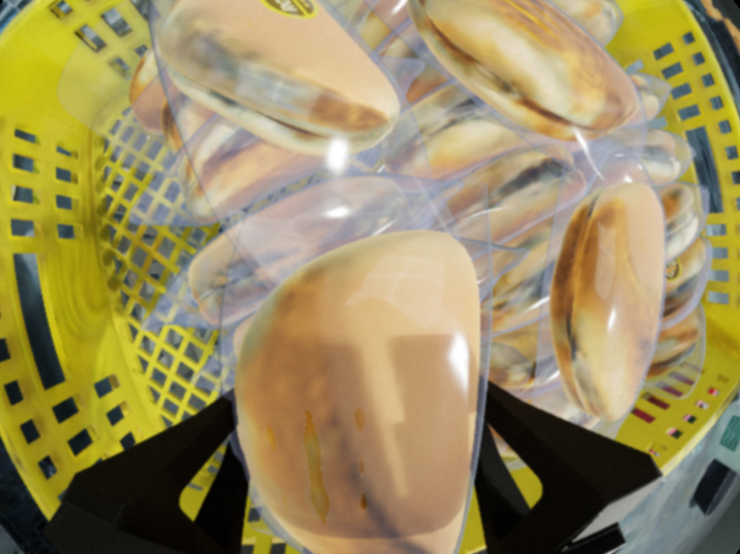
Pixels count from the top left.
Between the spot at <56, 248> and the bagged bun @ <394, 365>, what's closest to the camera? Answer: the bagged bun @ <394, 365>
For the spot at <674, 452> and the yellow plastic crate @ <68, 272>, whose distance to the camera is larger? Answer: the yellow plastic crate @ <68, 272>
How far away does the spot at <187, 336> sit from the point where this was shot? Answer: ~22.0 cm
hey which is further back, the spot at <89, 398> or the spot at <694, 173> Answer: the spot at <694, 173>
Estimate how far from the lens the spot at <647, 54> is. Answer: ~19.0 cm
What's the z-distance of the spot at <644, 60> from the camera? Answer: ~20.0 cm
